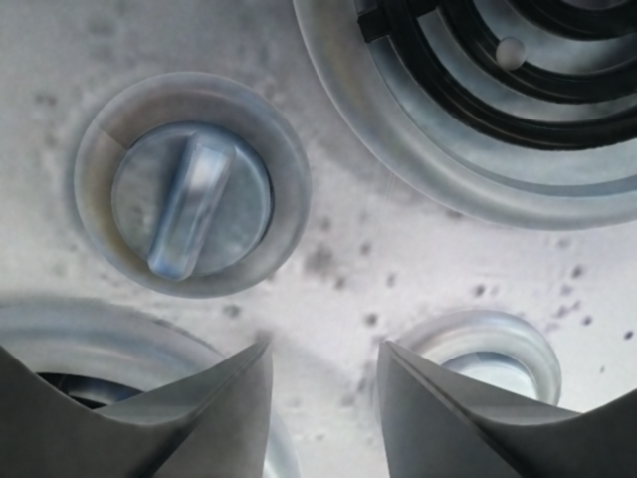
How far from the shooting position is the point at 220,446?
7.2cm

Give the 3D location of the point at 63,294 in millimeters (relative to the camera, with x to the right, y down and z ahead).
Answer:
(-63, 14, 141)

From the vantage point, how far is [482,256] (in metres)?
0.148

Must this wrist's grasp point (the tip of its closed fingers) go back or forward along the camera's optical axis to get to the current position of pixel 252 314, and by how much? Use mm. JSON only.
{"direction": "forward", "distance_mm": 19}

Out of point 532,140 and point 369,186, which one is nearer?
point 532,140

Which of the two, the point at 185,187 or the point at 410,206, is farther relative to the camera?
the point at 410,206

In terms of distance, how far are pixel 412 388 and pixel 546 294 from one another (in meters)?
0.083

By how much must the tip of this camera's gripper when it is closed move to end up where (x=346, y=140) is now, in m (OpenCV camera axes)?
(0.005, -0.050, 0.004)

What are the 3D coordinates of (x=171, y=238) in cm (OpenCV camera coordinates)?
(-3.0, 0.0, 11.6)

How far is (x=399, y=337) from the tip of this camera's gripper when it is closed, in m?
0.033

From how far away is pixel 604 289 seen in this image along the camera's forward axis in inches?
6.12

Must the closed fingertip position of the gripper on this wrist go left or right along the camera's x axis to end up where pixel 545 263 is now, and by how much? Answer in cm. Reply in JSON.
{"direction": "right", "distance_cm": 5.9}

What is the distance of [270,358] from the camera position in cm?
12.4

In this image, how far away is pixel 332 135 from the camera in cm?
13.2

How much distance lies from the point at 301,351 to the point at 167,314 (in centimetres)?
3.7

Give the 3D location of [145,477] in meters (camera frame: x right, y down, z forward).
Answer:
(-0.014, 0.019, 0.045)

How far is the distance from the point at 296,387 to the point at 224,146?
0.245 ft

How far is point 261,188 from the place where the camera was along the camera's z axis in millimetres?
124

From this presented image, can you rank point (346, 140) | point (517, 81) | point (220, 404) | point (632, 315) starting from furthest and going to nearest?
point (632, 315), point (346, 140), point (517, 81), point (220, 404)

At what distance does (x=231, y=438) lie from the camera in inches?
3.10

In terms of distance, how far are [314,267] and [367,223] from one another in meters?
0.018

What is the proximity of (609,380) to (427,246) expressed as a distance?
7.4cm

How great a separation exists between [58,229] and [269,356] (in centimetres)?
5.9

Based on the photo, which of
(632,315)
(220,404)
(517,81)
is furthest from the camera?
(632,315)

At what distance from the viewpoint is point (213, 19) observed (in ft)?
0.395

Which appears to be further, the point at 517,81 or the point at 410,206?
the point at 410,206

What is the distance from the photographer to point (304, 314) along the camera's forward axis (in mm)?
150
